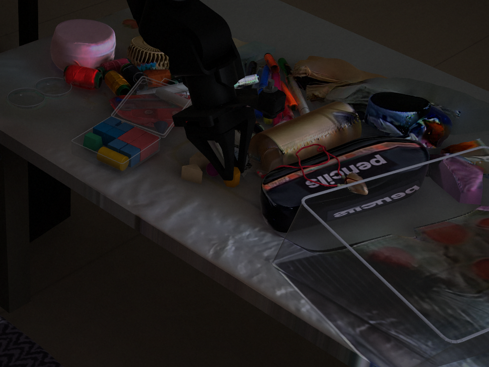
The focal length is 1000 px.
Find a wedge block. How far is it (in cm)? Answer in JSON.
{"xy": [196, 175], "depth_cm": 128.4}
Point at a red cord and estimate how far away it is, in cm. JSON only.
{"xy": [350, 177], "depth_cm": 123.0}
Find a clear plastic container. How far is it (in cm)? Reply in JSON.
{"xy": [159, 101], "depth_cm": 138.8}
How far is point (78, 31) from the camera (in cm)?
149.3
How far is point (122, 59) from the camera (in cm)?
149.2
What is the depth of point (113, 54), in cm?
150.4
